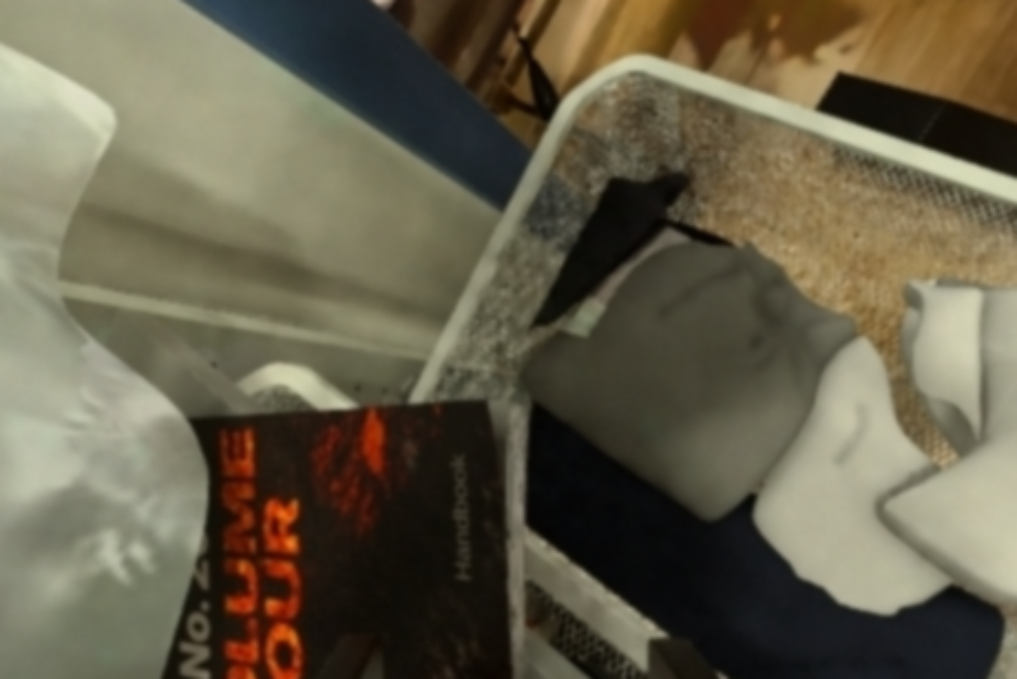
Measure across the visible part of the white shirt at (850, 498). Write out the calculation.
Actual size ≈ 13.1 cm
Endpoints: (807, 420), (908, 605)
Apparent size = √((908 - 807)² + (605 - 420)²) = 211 px
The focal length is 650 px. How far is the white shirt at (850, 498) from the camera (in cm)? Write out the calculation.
Depth = focal length × actual size / apparent size = 650 × 13.1 / 211 = 40.4 cm
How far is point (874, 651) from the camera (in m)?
0.419
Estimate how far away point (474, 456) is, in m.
0.183
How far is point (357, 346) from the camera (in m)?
0.432
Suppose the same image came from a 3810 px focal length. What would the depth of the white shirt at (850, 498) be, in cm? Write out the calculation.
Depth = focal length × actual size / apparent size = 3810 × 13.1 / 211 = 236.5 cm
